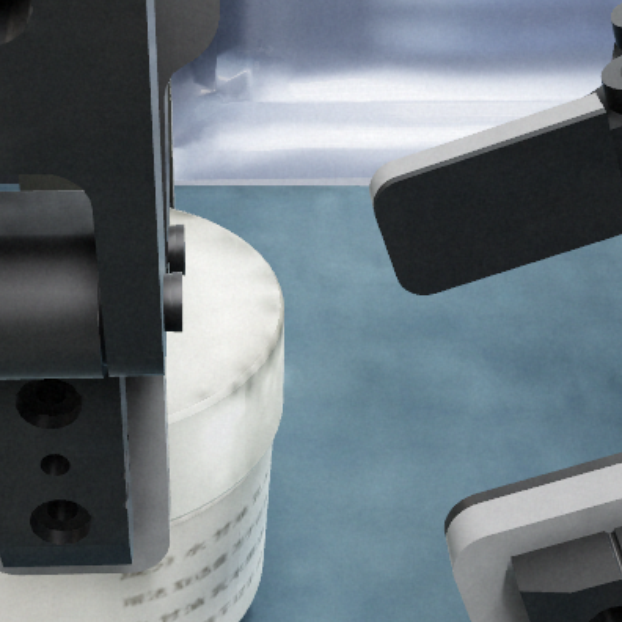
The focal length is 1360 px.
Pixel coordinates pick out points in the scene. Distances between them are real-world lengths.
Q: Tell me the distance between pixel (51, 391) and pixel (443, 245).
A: Roughly 93mm.
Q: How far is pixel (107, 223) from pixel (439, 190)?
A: Roughly 117mm.
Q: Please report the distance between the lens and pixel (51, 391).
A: Roughly 136mm.
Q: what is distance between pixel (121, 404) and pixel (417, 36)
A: Roughly 330mm.
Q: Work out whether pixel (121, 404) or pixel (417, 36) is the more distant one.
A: Pixel (417, 36).
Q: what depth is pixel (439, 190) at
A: Roughly 208mm.
